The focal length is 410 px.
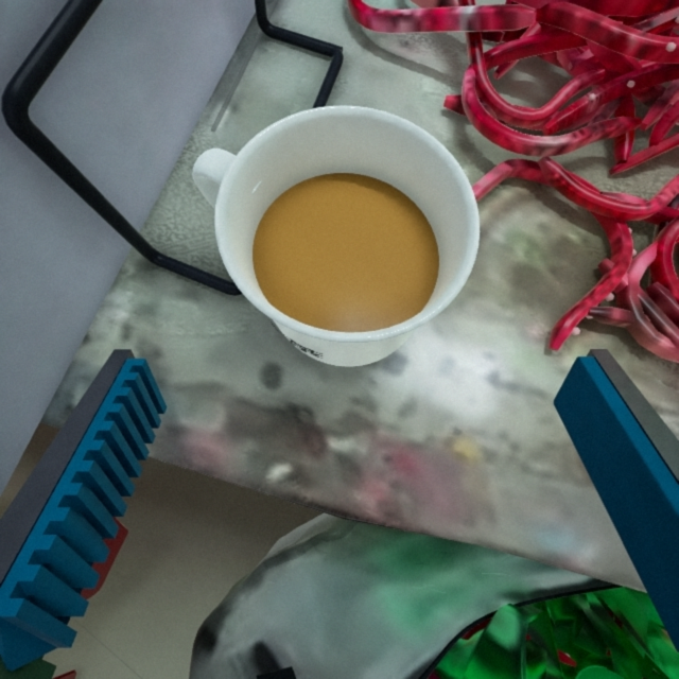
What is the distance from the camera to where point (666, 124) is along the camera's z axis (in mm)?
188

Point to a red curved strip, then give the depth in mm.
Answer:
(420, 16), 200 mm

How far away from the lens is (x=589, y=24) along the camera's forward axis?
17.8 cm

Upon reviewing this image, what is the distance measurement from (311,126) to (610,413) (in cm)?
11.1

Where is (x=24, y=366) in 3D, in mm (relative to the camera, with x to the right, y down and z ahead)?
(-121, 10, 157)

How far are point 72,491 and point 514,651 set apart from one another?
0.28m

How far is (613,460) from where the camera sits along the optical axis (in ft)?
0.25

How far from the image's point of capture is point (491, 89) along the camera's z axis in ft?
0.65

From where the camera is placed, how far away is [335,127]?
0.13 meters

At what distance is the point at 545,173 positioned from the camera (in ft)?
0.64

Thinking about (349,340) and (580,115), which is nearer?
(349,340)

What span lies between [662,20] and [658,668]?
34.7cm

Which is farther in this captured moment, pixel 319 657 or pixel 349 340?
pixel 319 657

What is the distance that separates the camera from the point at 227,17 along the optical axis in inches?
8.21

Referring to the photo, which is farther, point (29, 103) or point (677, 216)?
point (677, 216)

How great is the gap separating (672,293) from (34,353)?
0.859 ft

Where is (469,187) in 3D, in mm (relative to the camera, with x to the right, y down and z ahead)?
(36, -42, 114)

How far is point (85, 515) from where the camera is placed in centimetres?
6.7
